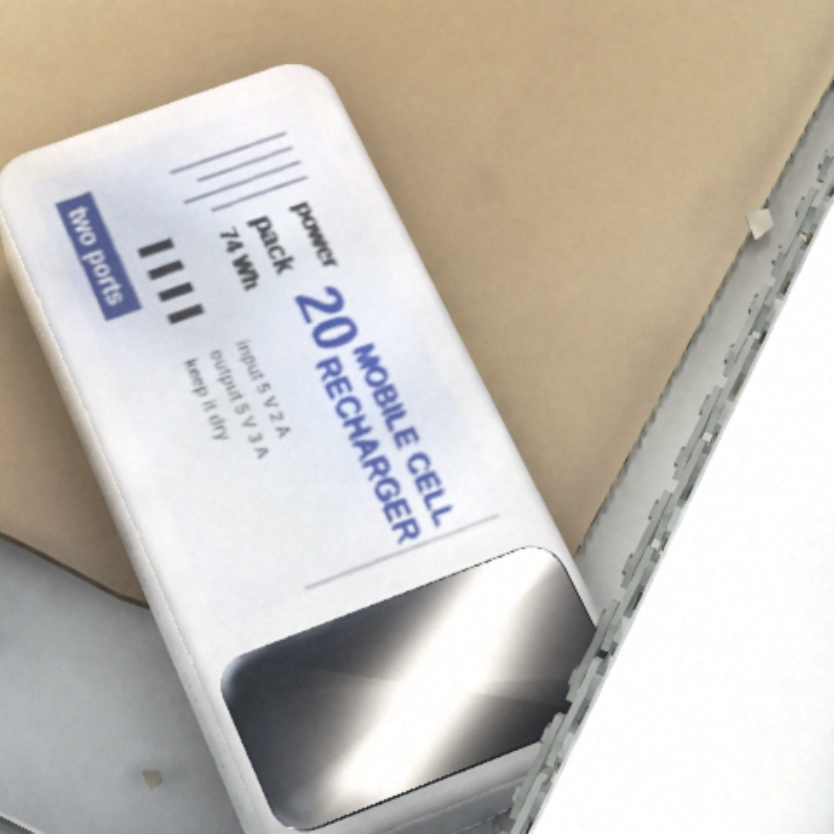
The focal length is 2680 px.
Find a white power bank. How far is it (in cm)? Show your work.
Position in the image: (285, 579)
Opposite edges: (125, 549), (489, 396)
Size in pixels = √((489 - 125)² + (549 - 396)²) = 395 px
True size ≈ 6.9 cm
Depth = focal length · true size / size in pixels = 2680 · 6.9 / 395 = 46.8 cm
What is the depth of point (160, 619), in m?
0.471
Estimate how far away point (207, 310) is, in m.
0.481
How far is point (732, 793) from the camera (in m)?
0.351
